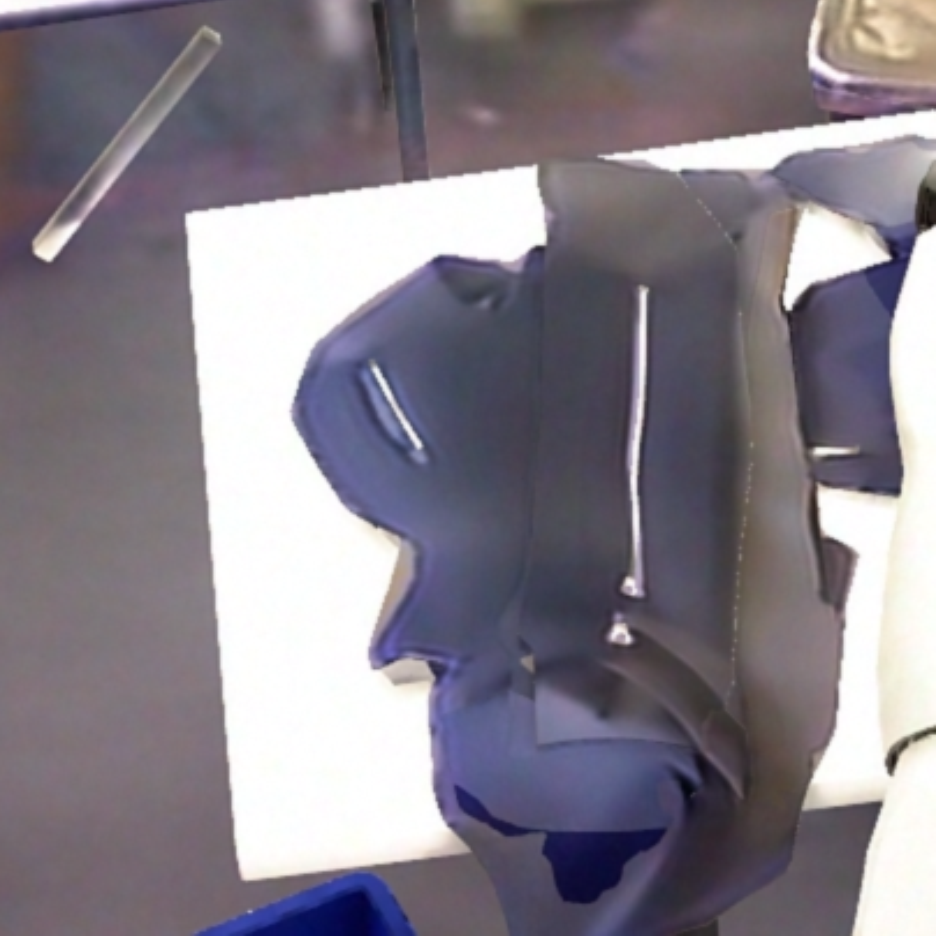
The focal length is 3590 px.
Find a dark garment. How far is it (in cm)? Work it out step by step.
Position in the image: (652, 462)
Edge pixels: (537, 449), (750, 458)
Span in pixels = √((750 − 537)² + (458 − 449)²) = 213 px
Real span ≈ 14.0 cm
Depth = focal length × real span ÷ span in pixels = 3590 × 14.0 ÷ 213 = 236.0 cm
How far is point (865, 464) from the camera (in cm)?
234.6
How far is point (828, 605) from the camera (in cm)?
226.5
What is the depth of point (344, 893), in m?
2.800
